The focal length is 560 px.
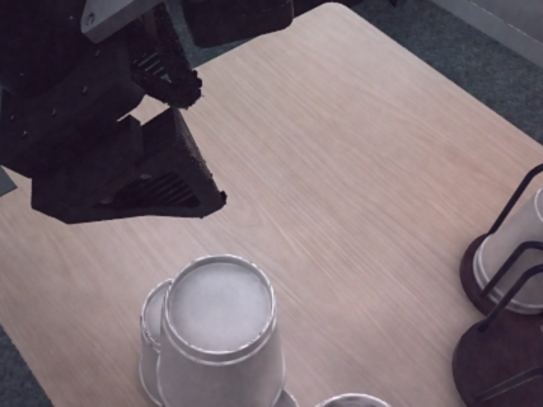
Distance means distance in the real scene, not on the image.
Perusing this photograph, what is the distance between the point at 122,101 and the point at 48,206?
55mm

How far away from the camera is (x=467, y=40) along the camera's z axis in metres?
1.820

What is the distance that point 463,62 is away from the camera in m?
1.752

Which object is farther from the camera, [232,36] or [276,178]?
[276,178]

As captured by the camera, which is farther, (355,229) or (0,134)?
(355,229)

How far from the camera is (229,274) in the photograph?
0.317 m

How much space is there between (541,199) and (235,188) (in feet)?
1.003

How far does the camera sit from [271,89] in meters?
0.709

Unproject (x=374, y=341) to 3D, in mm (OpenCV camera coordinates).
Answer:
(97, 130, 524)

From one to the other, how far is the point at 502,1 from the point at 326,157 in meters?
1.403

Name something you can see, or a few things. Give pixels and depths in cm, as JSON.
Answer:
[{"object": "cup holder", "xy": [497, 373], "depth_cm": 49.8}]

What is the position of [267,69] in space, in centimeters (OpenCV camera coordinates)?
(-0.5, -17.5, 73.1)

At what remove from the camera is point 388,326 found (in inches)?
21.00

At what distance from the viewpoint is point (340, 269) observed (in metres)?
0.566

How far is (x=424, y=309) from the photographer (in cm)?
54.6

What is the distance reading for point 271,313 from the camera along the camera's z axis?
0.297 metres

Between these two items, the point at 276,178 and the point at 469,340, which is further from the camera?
the point at 276,178

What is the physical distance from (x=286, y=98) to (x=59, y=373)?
40.5cm
